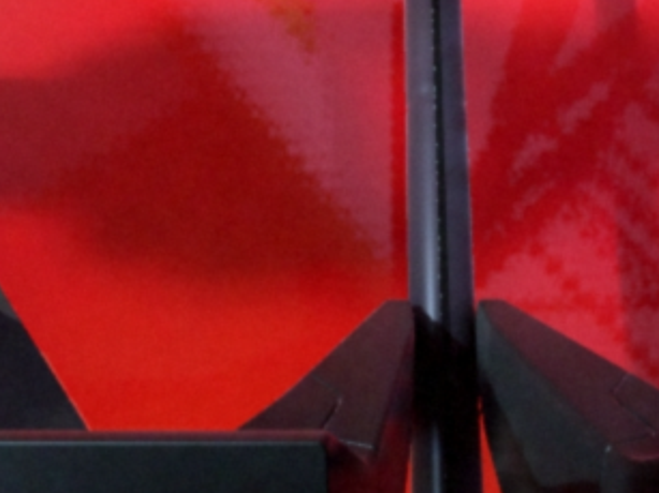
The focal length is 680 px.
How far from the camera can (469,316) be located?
0.11 m

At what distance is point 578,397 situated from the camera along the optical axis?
2.69 inches

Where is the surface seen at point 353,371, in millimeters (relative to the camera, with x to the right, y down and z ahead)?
(3, 15, 77)

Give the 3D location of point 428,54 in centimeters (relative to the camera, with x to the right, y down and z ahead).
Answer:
(1.9, -3.4, 12.4)

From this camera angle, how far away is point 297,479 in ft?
0.12

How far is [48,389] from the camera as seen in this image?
17.14 inches

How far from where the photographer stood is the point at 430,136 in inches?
4.64

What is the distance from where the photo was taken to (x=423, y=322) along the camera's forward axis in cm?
10.7

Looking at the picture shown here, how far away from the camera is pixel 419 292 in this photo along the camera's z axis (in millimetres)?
109

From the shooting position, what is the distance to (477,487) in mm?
98

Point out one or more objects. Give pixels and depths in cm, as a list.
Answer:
- black metal rod (449, 449): 9.9 cm
